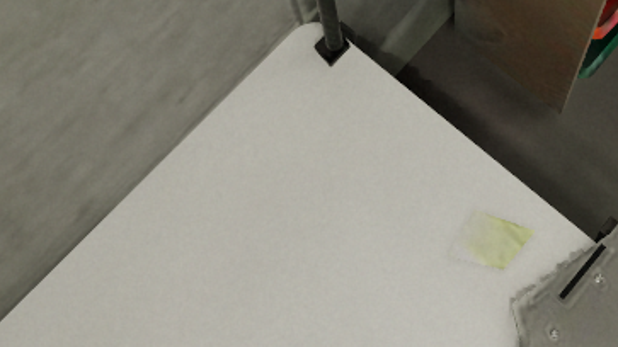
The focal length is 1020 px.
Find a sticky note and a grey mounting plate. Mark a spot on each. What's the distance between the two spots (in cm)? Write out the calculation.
Sticky note: at (489, 250), depth ~ 141.2 cm
Grey mounting plate: at (615, 284), depth ~ 137.0 cm
Offset across the image ~ 17.0 cm
Depth offset = 141.2 - 137.0 = 4.2 cm
Total distance = sqrt(offset across the image**2 + depth offset**2) = sqrt(17.0**2 + 4.2**2) = 17.5 cm
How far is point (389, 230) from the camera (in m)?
1.432
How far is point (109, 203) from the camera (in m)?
1.444
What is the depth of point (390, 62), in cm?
211.7
